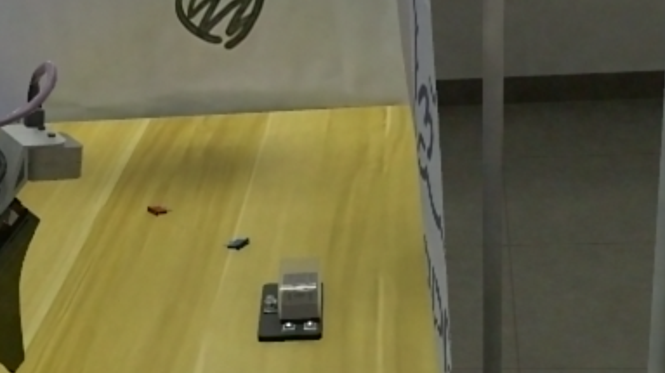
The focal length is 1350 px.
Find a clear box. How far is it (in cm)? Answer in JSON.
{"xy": [302, 278], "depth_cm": 106.0}
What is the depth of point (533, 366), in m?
2.52
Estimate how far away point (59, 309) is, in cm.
114.2
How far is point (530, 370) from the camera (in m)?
2.51
